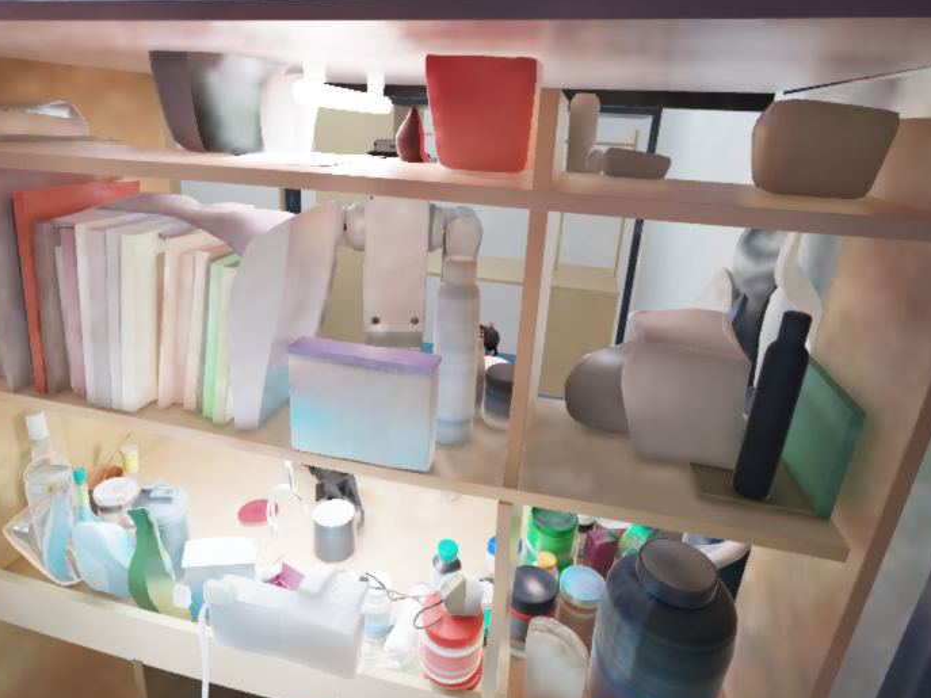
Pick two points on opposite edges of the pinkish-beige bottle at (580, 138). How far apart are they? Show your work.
Actual span ≈ 10.4 cm
Endpoints: (577, 173), (586, 93)
Span in pixels = √((586 - 577)² + (173 - 93)²) = 81 px
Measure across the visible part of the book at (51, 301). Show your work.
Actual span ≈ 26.9 cm
Endpoints: (49, 219), (55, 392)
Span in pixels = √((55 - 49)² + (392 - 219)²) = 173 px
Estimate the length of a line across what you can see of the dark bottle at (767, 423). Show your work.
Actual span ≈ 23.4 cm
Endpoints: (746, 497), (800, 311)
Span in pixels = √((800 - 746)² + (497 - 311)²) = 194 px
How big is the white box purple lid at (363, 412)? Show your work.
Actual span ≈ 19.8 cm
Endpoints: (290, 406), (436, 419)
Span in pixels = √((436 - 290)² + (419 - 406)²) = 147 px
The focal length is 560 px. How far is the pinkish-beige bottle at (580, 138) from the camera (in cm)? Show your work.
Depth = focal length · actual span / span in pixels = 560 · 10.4 / 81 = 71.9 cm
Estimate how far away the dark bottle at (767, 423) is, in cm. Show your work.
Depth = focal length · actual span / span in pixels = 560 · 23.4 / 194 = 67.5 cm
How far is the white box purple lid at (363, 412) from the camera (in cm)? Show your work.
Depth = focal length · actual span / span in pixels = 560 · 19.8 / 147 = 75.4 cm
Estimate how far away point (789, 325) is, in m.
0.611
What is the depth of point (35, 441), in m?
1.128
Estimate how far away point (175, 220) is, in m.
0.839
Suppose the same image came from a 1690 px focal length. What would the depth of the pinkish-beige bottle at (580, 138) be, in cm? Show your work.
Depth = focal length · actual span / span in pixels = 1690 · 10.4 / 81 = 217.0 cm
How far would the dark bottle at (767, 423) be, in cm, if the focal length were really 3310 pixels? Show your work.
Depth = focal length · actual span / span in pixels = 3310 · 23.4 / 194 = 399.2 cm
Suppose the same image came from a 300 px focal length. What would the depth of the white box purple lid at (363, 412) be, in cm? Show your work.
Depth = focal length · actual span / span in pixels = 300 · 19.8 / 147 = 40.4 cm
